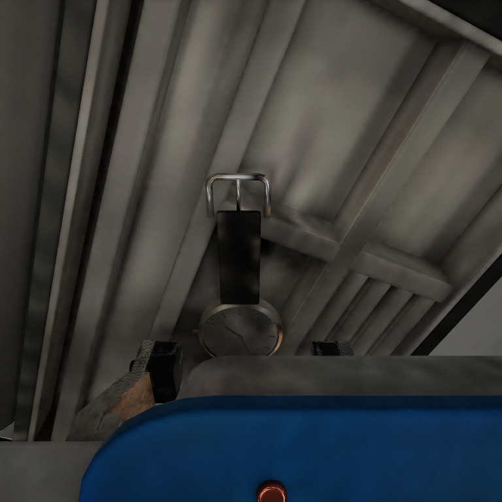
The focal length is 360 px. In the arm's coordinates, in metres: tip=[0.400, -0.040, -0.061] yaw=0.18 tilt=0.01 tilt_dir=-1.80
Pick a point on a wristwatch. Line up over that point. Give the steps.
Wristwatch: pixel (261, 327)
Spot straight below the gripper: (246, 341)
Error right in the picture: about 0.005 m
Error up in the picture: about 0.007 m
Picture right, in the arm's axes = (cos(yaw), sin(yaw)) = (cos(0.18), sin(0.18)) = (0.984, 0.179)
Picture up, in the arm's axes = (-sin(yaw), cos(yaw)) = (-0.179, 0.984)
Move = error right * picture right + error up * picture up = 0.005 * (0.984, 0.179) + 0.007 * (-0.179, 0.984) = (0.004, 0.008) m
Target = tip + move = (0.400, -0.040) + (0.004, 0.008) = (0.404, -0.032) m
Distance to move = sqrt(0.004^2 + 0.008^2) = 0.009 m
Lined up to begin with (within 0.02 m)? 0.009 < 0.02, so yes
